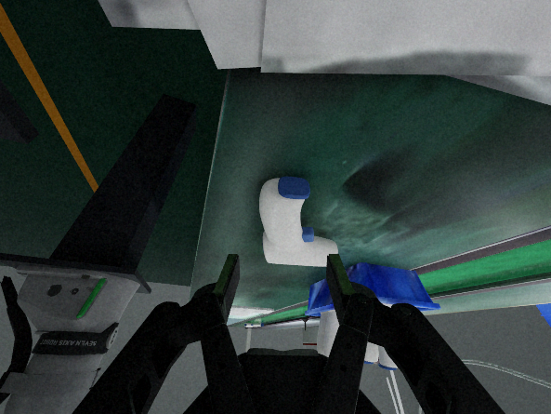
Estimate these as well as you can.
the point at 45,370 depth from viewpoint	0.353 m
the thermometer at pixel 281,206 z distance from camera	0.154 m
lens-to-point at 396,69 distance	0.084 m
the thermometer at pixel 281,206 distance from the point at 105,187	0.625 m
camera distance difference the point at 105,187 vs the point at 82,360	0.166 m
